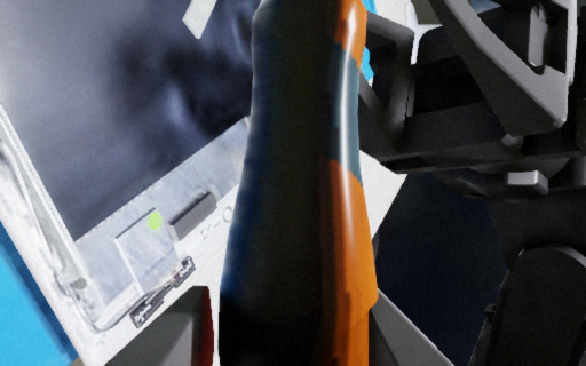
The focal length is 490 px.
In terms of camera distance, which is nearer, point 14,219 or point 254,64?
point 254,64

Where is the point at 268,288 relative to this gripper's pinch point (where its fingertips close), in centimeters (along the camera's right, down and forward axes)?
(-0.2, -0.8, -1.7)

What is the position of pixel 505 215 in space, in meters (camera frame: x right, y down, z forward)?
(0.128, 0.020, 0.296)

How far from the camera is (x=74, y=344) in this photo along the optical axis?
18.0 centimetres

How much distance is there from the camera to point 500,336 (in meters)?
0.337

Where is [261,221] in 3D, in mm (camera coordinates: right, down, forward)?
(-5, 6, 73)

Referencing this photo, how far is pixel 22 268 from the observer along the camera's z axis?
0.549 ft

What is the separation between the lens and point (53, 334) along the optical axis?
17.7cm

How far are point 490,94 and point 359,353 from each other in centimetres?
14.1

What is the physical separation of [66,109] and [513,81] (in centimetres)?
16.1

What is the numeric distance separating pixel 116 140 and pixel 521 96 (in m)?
0.156

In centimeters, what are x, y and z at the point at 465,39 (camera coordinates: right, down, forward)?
(6.0, -5.0, 17.0)

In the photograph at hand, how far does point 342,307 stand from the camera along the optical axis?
0.069m

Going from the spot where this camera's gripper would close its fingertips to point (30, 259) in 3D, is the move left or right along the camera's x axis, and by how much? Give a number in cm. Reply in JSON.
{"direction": "left", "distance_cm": 8.8}

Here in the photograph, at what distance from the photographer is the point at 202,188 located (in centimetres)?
24.3

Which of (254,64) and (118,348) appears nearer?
(254,64)

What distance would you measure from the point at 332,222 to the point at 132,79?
0.528 ft

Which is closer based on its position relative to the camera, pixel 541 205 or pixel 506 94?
pixel 506 94

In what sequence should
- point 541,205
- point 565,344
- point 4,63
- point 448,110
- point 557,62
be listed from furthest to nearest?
point 565,344 → point 541,205 → point 448,110 → point 557,62 → point 4,63

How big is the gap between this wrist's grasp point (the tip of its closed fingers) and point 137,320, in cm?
13.9

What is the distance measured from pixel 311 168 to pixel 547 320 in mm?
295

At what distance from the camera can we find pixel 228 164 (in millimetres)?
261

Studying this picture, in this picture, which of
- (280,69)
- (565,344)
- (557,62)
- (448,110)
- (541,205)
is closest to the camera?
(280,69)

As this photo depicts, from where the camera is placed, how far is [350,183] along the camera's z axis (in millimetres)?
74

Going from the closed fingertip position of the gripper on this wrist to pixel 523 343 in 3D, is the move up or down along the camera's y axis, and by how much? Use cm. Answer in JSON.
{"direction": "down", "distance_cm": 8.4}

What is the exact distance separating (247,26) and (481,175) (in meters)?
0.150

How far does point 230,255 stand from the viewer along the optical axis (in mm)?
77
